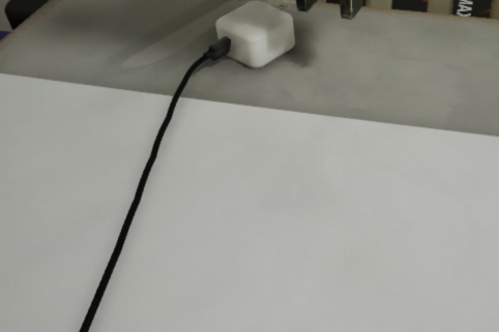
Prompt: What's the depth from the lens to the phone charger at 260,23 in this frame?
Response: around 45cm

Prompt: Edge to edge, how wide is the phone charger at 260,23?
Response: around 5cm

